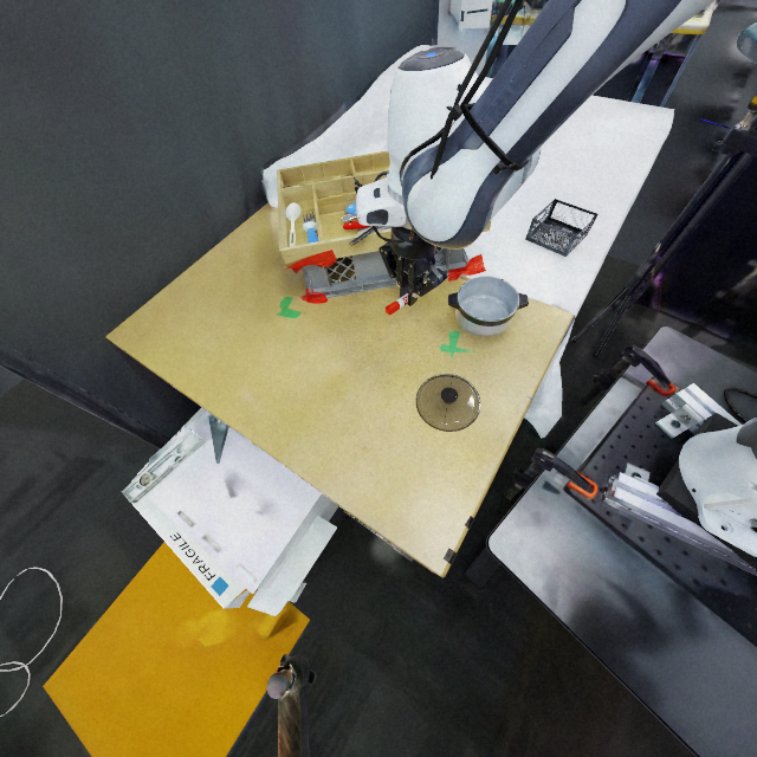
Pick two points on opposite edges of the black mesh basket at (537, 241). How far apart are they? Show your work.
Real span ≈ 12.2 cm
Edge pixels: (550, 250), (570, 204)
Span in pixels = √((570 − 550)² + (250 − 204)²) = 50 px
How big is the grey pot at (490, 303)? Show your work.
Real span ≈ 13.6 cm
Edge pixels: (461, 327), (507, 281)
Span in pixels = √((507 − 461)² + (327 − 281)²) = 65 px
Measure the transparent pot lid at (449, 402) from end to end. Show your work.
Real span ≈ 12.4 cm
Edge pixels: (415, 402), (481, 402)
Span in pixels = 481 − 415 = 66 px
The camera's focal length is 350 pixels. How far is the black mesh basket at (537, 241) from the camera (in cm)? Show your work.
Distance = focal length × real span ÷ span in pixels = 350 × 12.2 ÷ 50 = 85.4 cm
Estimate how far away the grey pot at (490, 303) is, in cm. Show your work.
Distance = focal length × real span ÷ span in pixels = 350 × 13.6 ÷ 65 = 73.2 cm
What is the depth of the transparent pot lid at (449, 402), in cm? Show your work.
Distance = focal length × real span ÷ span in pixels = 350 × 12.4 ÷ 66 = 65.8 cm
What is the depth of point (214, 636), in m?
1.119
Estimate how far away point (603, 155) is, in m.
1.039
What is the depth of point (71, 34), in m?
0.592
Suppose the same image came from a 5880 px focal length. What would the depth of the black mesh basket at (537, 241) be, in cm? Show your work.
Distance = focal length × real span ÷ span in pixels = 5880 × 12.2 ÷ 50 = 1434.7 cm
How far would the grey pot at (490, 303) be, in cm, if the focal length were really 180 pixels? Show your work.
Distance = focal length × real span ÷ span in pixels = 180 × 13.6 ÷ 65 = 37.7 cm
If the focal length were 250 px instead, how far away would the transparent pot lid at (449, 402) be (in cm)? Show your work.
Distance = focal length × real span ÷ span in pixels = 250 × 12.4 ÷ 66 = 47.0 cm
